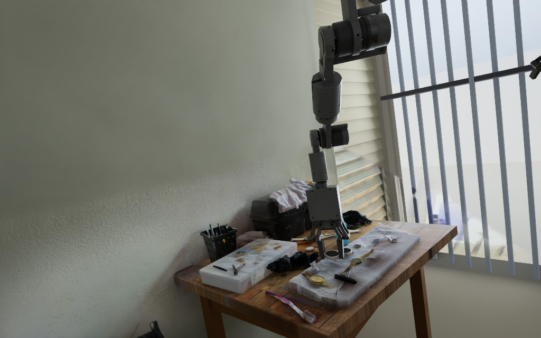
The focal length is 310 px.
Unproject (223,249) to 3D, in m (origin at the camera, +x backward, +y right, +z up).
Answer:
(-1.084, -0.164, -0.280)

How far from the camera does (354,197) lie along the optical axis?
2169 mm

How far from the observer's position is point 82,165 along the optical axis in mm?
901

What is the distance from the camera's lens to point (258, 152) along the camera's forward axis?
4.622 ft

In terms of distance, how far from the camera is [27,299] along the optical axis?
2.600 feet

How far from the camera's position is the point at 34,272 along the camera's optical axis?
805 millimetres

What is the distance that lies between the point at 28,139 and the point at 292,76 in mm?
1167

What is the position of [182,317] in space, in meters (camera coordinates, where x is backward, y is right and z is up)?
(-1.088, -0.309, -0.517)

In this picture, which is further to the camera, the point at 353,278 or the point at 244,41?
the point at 244,41

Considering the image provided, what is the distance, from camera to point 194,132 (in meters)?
1.175

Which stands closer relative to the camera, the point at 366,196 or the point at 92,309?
the point at 92,309

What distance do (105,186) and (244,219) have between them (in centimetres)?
56.8

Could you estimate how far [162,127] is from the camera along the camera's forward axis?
108.5cm

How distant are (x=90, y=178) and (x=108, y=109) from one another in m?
0.217

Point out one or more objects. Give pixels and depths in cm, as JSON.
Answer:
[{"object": "black glove", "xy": [279, 266], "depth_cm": 94.8}, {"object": "white rags", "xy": [297, 196], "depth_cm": 126.3}, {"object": "gold watch", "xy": [316, 279], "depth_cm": 81.7}, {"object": "clear organiser box", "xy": [236, 284], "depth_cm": 86.8}, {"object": "toothbrush", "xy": [307, 316], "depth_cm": 69.4}, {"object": "white towel", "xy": [364, 270], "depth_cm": 85.1}]

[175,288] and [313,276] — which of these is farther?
[175,288]

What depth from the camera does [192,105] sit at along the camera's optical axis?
3.847 ft

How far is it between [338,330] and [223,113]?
90.6 cm
